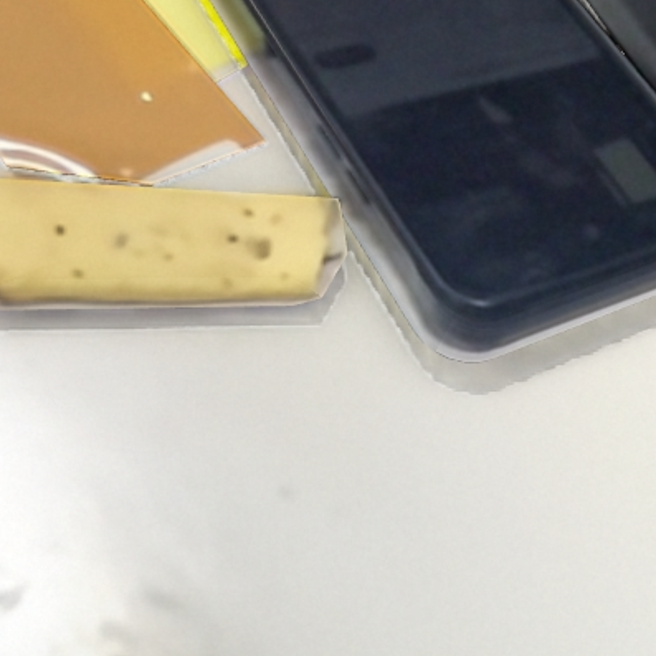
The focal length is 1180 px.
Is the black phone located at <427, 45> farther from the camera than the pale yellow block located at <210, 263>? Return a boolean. True
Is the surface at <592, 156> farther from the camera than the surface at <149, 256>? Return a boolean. True
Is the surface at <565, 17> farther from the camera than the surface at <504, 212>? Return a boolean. True
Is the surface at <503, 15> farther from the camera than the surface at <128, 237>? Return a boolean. True
